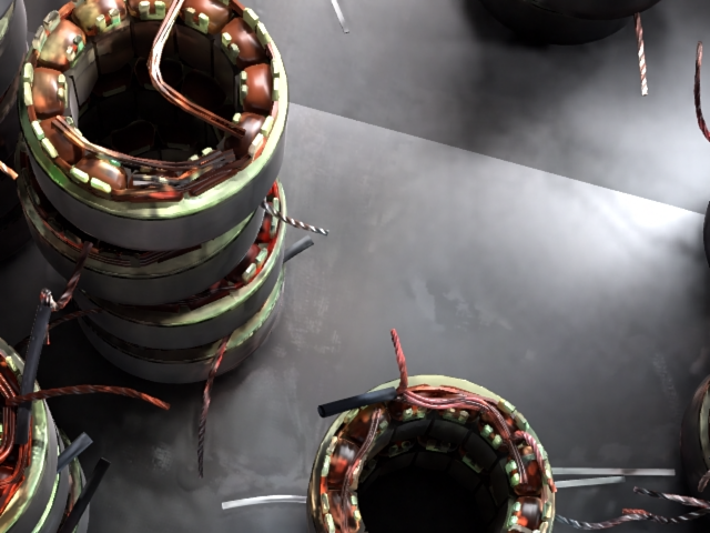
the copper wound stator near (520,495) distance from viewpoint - 75.6 centimetres
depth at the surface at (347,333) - 88.5 centimetres
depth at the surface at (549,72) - 95.3 centimetres
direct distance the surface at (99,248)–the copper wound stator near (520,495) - 23.7 centimetres
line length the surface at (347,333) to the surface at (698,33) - 29.9 centimetres
